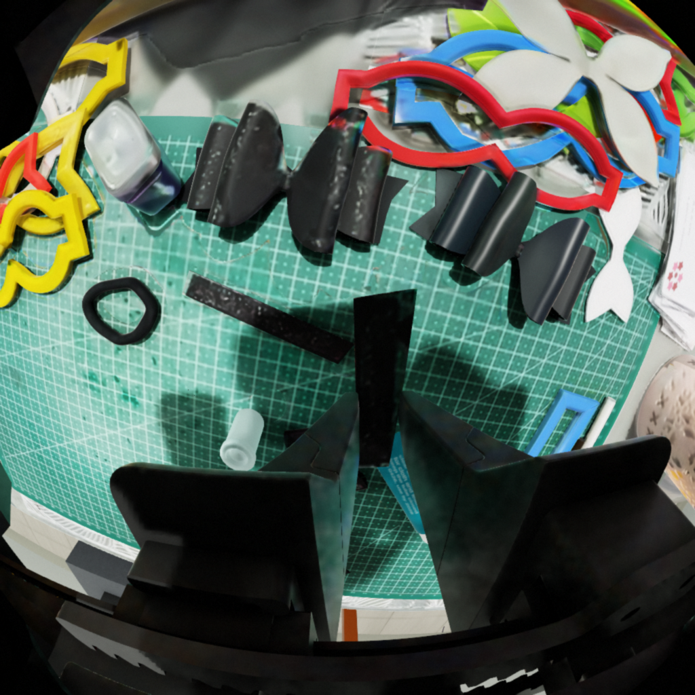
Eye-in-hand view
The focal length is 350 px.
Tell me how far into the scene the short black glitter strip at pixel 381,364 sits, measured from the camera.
105 mm
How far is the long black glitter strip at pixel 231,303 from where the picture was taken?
148 mm
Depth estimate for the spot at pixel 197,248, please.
141 mm
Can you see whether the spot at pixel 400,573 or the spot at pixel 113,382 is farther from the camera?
the spot at pixel 400,573
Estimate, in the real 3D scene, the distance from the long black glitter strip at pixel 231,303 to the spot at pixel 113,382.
88 mm
